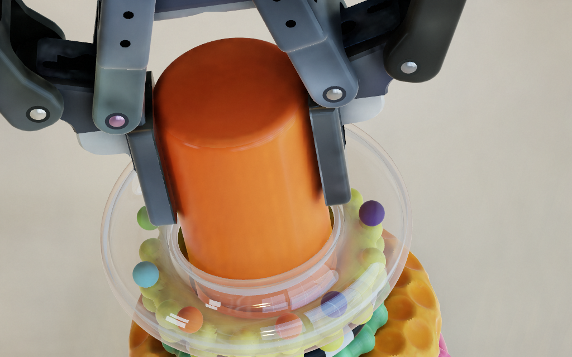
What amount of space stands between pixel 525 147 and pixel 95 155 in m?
0.163

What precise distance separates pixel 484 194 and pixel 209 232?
246 millimetres

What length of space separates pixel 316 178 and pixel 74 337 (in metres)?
0.233

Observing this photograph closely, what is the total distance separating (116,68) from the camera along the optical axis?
50.5 cm

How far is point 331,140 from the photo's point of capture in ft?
1.755

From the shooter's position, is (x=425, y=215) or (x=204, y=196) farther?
(x=425, y=215)

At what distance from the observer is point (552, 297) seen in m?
0.745

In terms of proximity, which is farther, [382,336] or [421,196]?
[421,196]

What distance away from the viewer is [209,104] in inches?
21.02

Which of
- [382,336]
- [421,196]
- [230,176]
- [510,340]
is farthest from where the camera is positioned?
[421,196]

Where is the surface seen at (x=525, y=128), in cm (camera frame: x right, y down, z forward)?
(8.9, -1.9, 79.9)

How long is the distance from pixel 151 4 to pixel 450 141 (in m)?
0.323

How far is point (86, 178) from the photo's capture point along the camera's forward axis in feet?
2.666

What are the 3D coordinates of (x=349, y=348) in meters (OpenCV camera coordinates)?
(0.017, 0.046, 0.583)

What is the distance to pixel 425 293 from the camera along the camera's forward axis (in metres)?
0.606

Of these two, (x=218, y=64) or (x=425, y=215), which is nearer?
(x=218, y=64)

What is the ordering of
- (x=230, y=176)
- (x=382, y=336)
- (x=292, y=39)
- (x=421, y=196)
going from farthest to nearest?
(x=421, y=196), (x=382, y=336), (x=230, y=176), (x=292, y=39)

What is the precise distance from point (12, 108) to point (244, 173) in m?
0.059

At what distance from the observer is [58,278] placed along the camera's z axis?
0.782 m

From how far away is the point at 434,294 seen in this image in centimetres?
60.8

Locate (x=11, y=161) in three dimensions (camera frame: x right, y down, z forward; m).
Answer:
(-0.105, -0.007, 0.824)

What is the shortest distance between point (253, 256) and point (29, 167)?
281 mm

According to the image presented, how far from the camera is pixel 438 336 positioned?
23.92 inches
